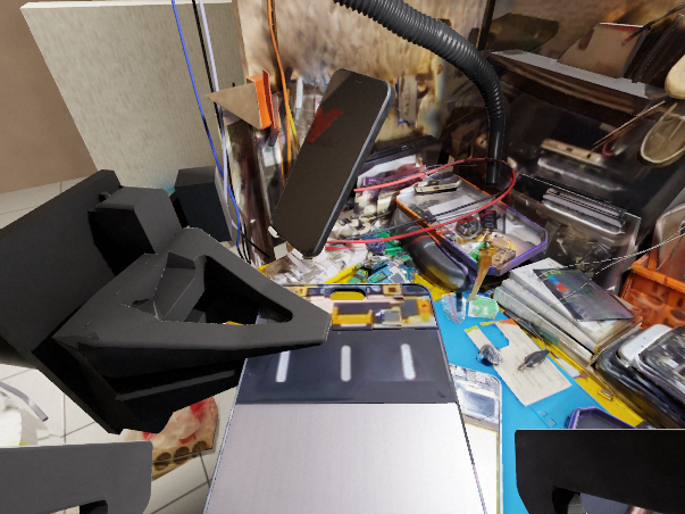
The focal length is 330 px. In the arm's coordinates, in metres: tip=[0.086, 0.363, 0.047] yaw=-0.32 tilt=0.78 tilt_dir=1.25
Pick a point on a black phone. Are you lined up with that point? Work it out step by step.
Black phone: pixel (331, 176)
Going straight down, the gripper lands at: (335, 492)
Gap right in the image ≈ -0.013 m
Gap up in the image ≈ 0.263 m
Image right, in the arm's axes = (cos(yaw), sin(yaw)) = (cos(-0.32), sin(-0.32)) = (0.949, -0.315)
Image up, in the arm's axes = (-sin(yaw), cos(yaw)) = (0.315, 0.949)
Move = gap right × image right + gap up × image up = -0.013 × (0.949, -0.315) + 0.263 × (0.315, 0.949) = (0.071, 0.254) m
Goal = tip + move = (0.086, 0.363) + (0.071, 0.254) = (0.157, 0.617) m
Length of the move = √(0.071² + 0.254²) = 0.264 m
Lined up (within 0.02 m)? 0.264 ≥ 0.02, so no
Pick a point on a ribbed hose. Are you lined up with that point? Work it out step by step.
Ribbed hose: pixel (460, 49)
Going straight down, the gripper lands at: (335, 492)
Gap right in the image ≈ 0.098 m
Gap up in the image ≈ 0.303 m
Image right, in the arm's axes = (cos(yaw), sin(yaw)) = (cos(-0.32), sin(-0.32)) = (0.949, -0.315)
Image up, in the arm's axes = (-sin(yaw), cos(yaw)) = (0.315, 0.949)
Move = gap right × image right + gap up × image up = 0.098 × (0.949, -0.315) + 0.303 × (0.315, 0.949) = (0.188, 0.257) m
Goal = tip + move = (0.086, 0.363) + (0.188, 0.257) = (0.274, 0.620) m
Length of the move = √(0.188² + 0.257²) = 0.318 m
Lined up (within 0.02 m)? 0.318 ≥ 0.02, so no
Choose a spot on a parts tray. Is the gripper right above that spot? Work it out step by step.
Parts tray: pixel (518, 237)
Going straight down, the gripper lands at: (335, 492)
Gap right in the image ≈ 0.189 m
Gap up in the image ≈ 0.271 m
Image right, in the arm's axes = (cos(yaw), sin(yaw)) = (cos(-0.32), sin(-0.32)) = (0.949, -0.315)
Image up, in the arm's axes = (-sin(yaw), cos(yaw)) = (0.315, 0.949)
Move = gap right × image right + gap up × image up = 0.189 × (0.949, -0.315) + 0.271 × (0.315, 0.949) = (0.265, 0.198) m
Goal = tip + move = (0.086, 0.363) + (0.265, 0.198) = (0.351, 0.561) m
Length of the move = √(0.265² + 0.198²) = 0.331 m
Lined up (within 0.02 m)? 0.331 ≥ 0.02, so no
